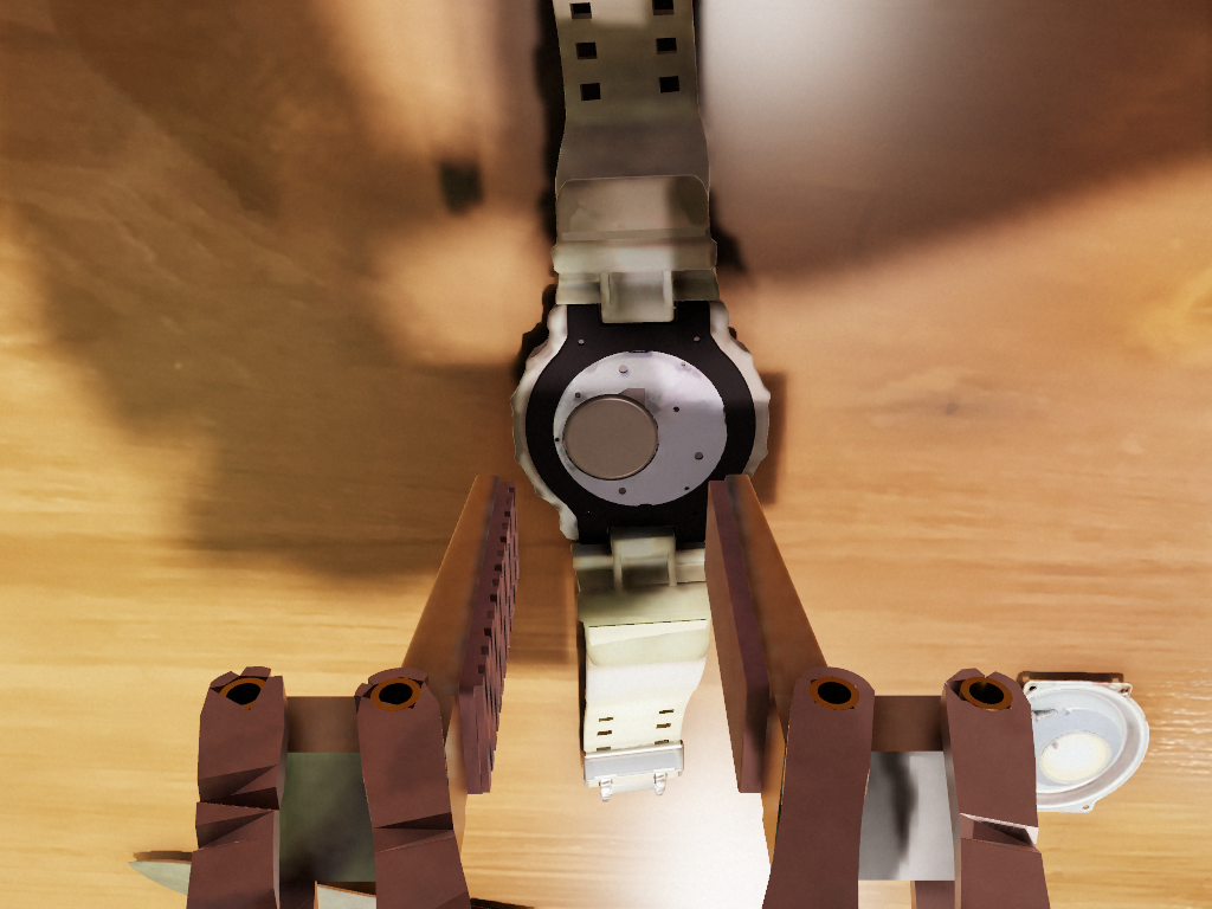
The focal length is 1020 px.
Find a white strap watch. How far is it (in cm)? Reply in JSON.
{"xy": [636, 171], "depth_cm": 18.3}
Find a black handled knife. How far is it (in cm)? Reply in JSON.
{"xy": [154, 871], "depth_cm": 28.6}
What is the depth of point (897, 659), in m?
0.254
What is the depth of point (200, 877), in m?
0.099
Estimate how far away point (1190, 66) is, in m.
0.190
